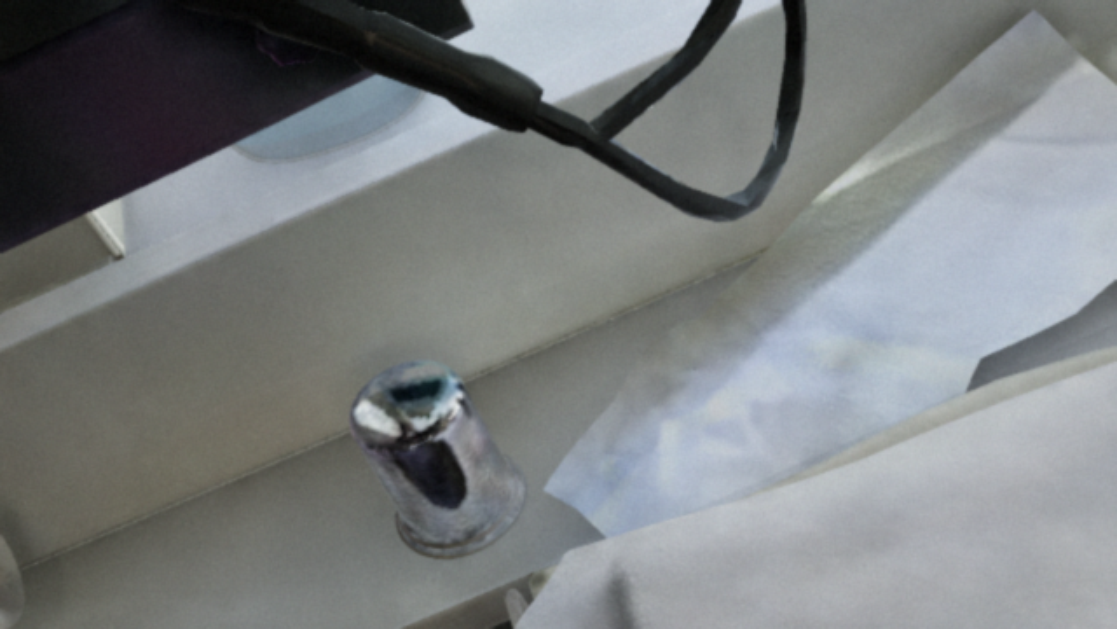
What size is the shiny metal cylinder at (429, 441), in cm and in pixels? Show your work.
Physical size ~ 7.2 cm
Edges: (391, 366), (483, 545)
Apparent size = sqrt((483 - 391)**2 + (545 - 366)**2) = 201 px
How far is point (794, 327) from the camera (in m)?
0.552
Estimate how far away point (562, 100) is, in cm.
57.2
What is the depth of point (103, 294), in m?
0.590
